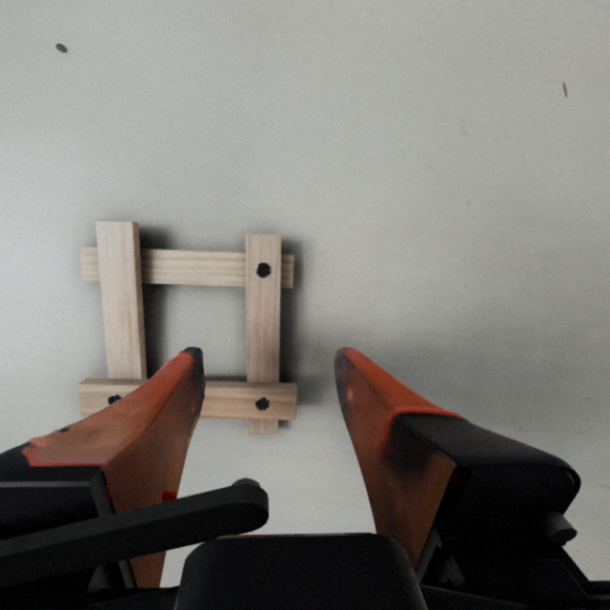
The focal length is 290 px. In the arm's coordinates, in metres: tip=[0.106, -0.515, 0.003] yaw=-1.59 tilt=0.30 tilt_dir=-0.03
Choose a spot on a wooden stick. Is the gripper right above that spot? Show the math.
Wooden stick: pixel (262, 323)
Spot straight below the gripper: (272, 345)
Gap right in the image ≈ -0.006 m
Gap up in the image ≈ 0.012 m
Image right, in the arm's axes = (cos(yaw), sin(yaw)) = (cos(-1.59), sin(-1.59)) = (-0.019, -1.000)
Image up, in the arm's axes = (-sin(yaw), cos(yaw)) = (1.000, -0.019)
Move = gap right · image right + gap up · image up = -0.006 · (-0.019, -1.000) + 0.012 · (1.000, -0.019) = (0.012, 0.006) m
Target = tip + move = (0.106, -0.515) + (0.012, 0.006) = (0.118, -0.509) m
Distance to move = √(0.012² + 0.006²) = 0.013 m
Lined up (within 0.02 m)? 0.013 < 0.02, so yes
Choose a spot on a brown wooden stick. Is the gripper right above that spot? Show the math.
Brown wooden stick: pixel (223, 399)
Spot straight below the gripper: (272, 345)
Gap right in the image ≈ -0.025 m
Gap up in the image ≈ -0.027 m
Image right, in the arm's axes = (cos(yaw), sin(yaw)) = (cos(-1.59), sin(-1.59)) = (-0.019, -1.000)
Image up, in the arm's axes = (-sin(yaw), cos(yaw)) = (1.000, -0.019)
Move = gap right · image right + gap up · image up = -0.025 · (-0.019, -1.000) + (-0.027) · (1.000, -0.019) = (-0.027, 0.026) m
Target = tip + move = (0.106, -0.515) + (-0.027, 0.026) = (0.079, -0.489) m
Distance to move = √((-0.027)² + 0.026²) = 0.037 m
Lined up (within 0.02 m)? 0.037 ≥ 0.02, so no
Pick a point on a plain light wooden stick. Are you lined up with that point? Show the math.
Plain light wooden stick: pixel (160, 273)
Spot straight below the gripper: (272, 345)
Gap right in the image ≈ -0.059 m
Gap up in the image ≈ 0.037 m
Image right, in the arm's axes = (cos(yaw), sin(yaw)) = (cos(-1.59), sin(-1.59)) = (-0.019, -1.000)
Image up, in the arm's axes = (-sin(yaw), cos(yaw)) = (1.000, -0.019)
Move = gap right · image right + gap up · image up = -0.059 · (-0.019, -1.000) + 0.037 · (1.000, -0.019) = (0.038, 0.058) m
Target = tip + move = (0.106, -0.515) + (0.038, 0.058) = (0.144, -0.457) m
Distance to move = √(0.038² + 0.058²) = 0.069 m
Lined up (within 0.02 m)? 0.069 ≥ 0.02, so no
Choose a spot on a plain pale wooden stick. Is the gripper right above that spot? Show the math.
Plain pale wooden stick: pixel (125, 354)
Spot straight below the gripper: (272, 345)
Gap right in the image ≈ -0.076 m
Gap up in the image ≈ -0.005 m
Image right, in the arm's axes = (cos(yaw), sin(yaw)) = (cos(-1.59), sin(-1.59)) = (-0.019, -1.000)
Image up, in the arm's axes = (-sin(yaw), cos(yaw)) = (1.000, -0.019)
Move = gap right · image right + gap up · image up = -0.076 · (-0.019, -1.000) + (-0.005) · (1.000, -0.019) = (-0.004, 0.076) m
Target = tip + move = (0.106, -0.515) + (-0.004, 0.076) = (0.102, -0.439) m
Distance to move = √((-0.004)² + 0.076²) = 0.076 m
Lined up (within 0.02 m)? 0.076 ≥ 0.02, so no
